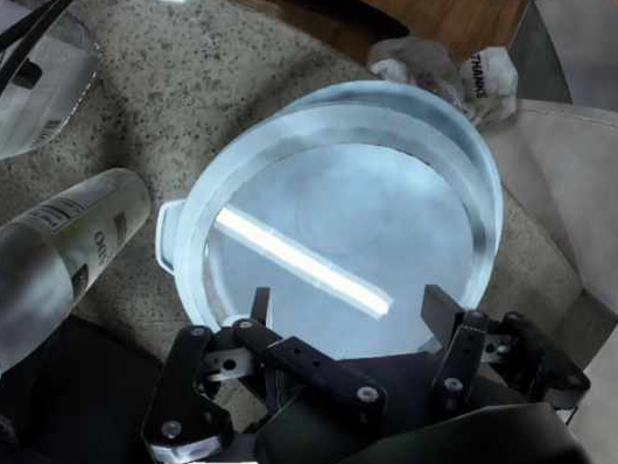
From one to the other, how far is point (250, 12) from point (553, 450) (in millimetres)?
249

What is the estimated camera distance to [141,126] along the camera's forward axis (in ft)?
0.604

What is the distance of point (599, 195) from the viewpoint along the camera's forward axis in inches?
15.73

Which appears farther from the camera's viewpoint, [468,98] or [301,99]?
[468,98]

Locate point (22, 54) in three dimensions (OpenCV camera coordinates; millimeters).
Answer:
(-79, -52, 44)

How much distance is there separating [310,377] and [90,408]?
0.708 ft

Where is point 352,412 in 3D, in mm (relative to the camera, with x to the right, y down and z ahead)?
(11, 44, 64)

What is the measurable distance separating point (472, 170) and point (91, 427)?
303mm

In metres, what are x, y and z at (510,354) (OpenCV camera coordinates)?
(0.095, 0.055, 0.108)

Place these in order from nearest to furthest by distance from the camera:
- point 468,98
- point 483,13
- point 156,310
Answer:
1. point 156,310
2. point 468,98
3. point 483,13

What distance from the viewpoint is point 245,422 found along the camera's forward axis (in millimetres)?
229

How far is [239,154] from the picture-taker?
12.0cm

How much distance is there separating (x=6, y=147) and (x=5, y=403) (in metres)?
0.160

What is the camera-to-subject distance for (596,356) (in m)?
0.301

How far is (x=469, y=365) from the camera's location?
76 mm

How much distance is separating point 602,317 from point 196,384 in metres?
0.592

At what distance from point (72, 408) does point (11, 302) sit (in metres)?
0.165

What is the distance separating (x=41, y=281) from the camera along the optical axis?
7.7 cm

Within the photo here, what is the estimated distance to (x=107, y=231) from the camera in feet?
0.435

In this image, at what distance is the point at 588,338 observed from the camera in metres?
0.325

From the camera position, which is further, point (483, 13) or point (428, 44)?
point (483, 13)

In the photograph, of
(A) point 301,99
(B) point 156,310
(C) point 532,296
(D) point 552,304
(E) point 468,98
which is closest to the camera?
(A) point 301,99

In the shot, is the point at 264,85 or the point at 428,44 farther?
the point at 428,44
